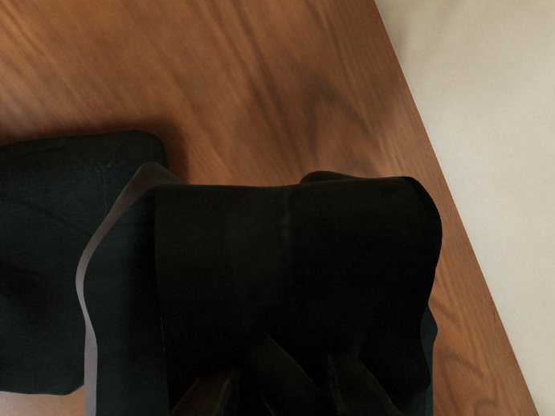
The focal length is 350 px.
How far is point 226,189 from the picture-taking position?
0.088 metres

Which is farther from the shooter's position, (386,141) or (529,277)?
(529,277)

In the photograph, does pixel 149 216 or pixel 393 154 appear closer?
pixel 149 216

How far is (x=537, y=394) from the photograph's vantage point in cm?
56.4

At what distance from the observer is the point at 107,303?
8.5cm

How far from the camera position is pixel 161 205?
0.268ft

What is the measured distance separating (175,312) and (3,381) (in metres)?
0.255

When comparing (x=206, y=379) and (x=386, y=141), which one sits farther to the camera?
(x=386, y=141)

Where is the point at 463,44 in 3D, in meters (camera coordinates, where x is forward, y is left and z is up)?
(0.292, -0.156, 0.138)

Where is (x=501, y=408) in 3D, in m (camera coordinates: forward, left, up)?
(0.558, -0.358, -0.320)

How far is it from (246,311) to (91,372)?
48 millimetres

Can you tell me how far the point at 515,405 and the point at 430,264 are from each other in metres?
0.673

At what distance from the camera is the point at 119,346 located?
0.287 feet

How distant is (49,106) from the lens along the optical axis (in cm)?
25.8

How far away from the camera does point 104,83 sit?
26.8 centimetres

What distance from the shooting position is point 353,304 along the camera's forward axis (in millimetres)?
84

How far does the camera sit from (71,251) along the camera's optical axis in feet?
0.787

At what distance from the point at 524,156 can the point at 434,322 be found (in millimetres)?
268

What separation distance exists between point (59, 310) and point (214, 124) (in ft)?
0.599

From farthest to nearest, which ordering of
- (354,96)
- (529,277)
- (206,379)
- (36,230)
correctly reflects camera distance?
(529,277) > (354,96) > (36,230) > (206,379)

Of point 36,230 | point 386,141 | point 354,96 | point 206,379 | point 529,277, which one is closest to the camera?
point 206,379

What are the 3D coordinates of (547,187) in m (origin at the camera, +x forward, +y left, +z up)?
(0.311, -0.242, 0.018)

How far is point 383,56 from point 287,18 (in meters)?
0.109
